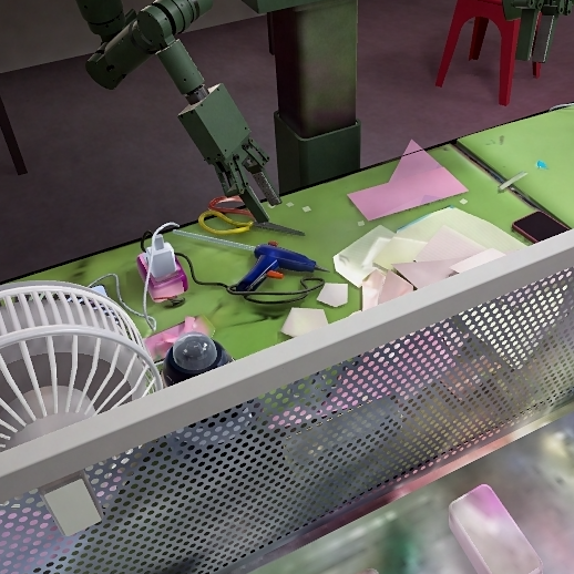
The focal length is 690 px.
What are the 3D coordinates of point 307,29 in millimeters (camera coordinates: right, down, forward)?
(37, -466, 1229)

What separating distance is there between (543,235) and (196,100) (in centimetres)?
61.6

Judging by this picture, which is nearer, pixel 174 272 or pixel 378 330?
pixel 378 330

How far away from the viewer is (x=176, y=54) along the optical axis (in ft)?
3.42

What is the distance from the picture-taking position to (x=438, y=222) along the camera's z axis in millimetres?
1191

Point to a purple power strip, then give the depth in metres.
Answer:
(175, 280), 1.082 metres

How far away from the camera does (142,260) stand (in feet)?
3.67

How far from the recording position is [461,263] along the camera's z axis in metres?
1.07

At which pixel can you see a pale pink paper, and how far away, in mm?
(442, 250), 1122 mm

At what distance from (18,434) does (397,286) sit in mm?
639

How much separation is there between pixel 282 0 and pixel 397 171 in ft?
1.26

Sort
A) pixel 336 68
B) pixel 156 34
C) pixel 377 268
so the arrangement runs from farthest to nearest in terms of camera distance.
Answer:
pixel 336 68 > pixel 377 268 > pixel 156 34

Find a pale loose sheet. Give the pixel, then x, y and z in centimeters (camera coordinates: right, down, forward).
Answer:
[354, 258], at (11.2, -4.7, 114.1)

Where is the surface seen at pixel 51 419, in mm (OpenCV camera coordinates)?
(-193, 108, 572)

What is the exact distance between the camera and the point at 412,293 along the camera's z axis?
61.4cm

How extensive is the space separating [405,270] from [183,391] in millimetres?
613

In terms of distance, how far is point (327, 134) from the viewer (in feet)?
4.54

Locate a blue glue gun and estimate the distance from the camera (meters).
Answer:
[267, 256], 1.120 meters

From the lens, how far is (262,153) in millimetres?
1173

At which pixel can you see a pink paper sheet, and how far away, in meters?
(430, 181), 1.293 meters

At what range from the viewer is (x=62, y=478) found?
54.0cm

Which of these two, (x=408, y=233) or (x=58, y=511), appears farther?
(x=408, y=233)
